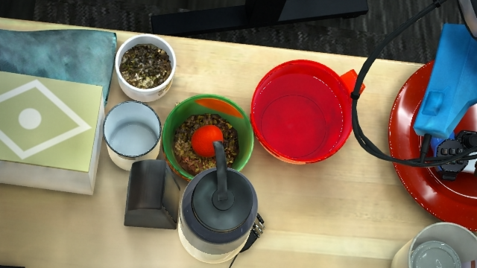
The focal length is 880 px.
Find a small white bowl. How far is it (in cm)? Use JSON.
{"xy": [159, 91], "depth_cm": 117.8}
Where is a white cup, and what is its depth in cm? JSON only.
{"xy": [126, 142], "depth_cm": 119.5}
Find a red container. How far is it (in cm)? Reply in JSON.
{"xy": [310, 95], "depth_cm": 119.5}
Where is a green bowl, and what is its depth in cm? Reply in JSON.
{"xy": [245, 141], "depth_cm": 117.1}
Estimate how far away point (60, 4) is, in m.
2.290
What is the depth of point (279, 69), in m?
1.173
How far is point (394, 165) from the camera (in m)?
1.199
